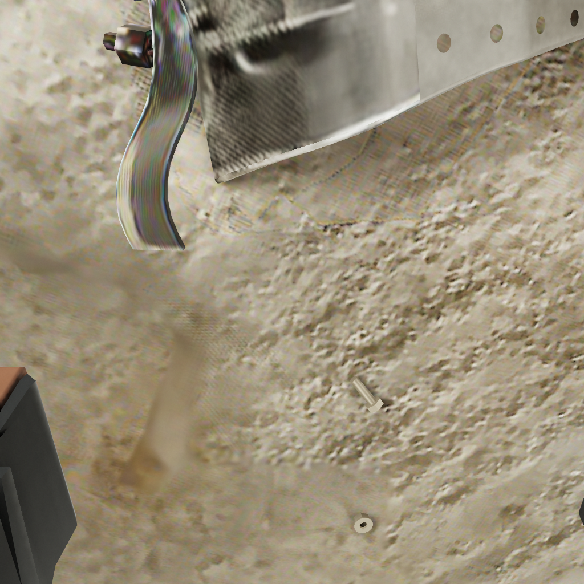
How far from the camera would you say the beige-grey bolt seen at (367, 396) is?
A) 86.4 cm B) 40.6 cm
B)

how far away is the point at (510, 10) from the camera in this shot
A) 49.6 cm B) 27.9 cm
B)

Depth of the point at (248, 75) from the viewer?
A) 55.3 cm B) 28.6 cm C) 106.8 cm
B)

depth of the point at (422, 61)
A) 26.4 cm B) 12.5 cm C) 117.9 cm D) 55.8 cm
A)

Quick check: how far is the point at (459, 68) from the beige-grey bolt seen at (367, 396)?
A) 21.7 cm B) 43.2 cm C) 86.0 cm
A)

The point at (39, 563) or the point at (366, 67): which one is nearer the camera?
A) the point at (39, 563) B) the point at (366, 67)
A)

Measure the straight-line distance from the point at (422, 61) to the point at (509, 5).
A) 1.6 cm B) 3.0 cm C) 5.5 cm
C)

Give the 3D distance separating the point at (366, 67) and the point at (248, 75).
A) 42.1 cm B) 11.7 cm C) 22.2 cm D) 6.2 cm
D)

